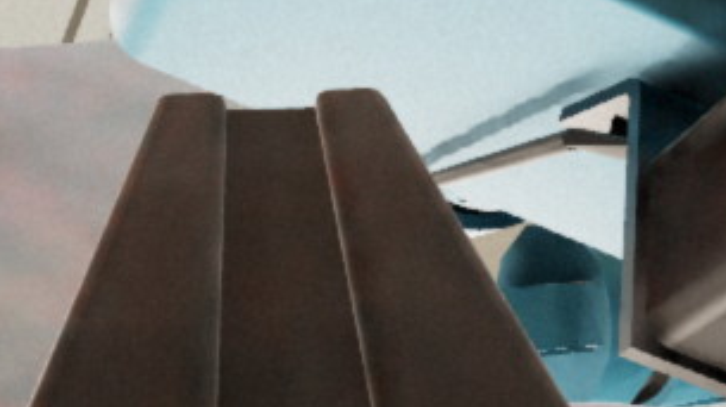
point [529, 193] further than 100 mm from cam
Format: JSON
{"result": true}
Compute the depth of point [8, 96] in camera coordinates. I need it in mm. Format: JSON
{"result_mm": 1168}
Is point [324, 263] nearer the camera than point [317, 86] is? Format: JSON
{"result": true}
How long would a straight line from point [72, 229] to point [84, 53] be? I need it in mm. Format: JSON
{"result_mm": 819}
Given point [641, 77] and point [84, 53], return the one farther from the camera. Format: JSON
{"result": "point [84, 53]"}
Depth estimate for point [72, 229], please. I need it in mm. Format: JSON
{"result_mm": 855}
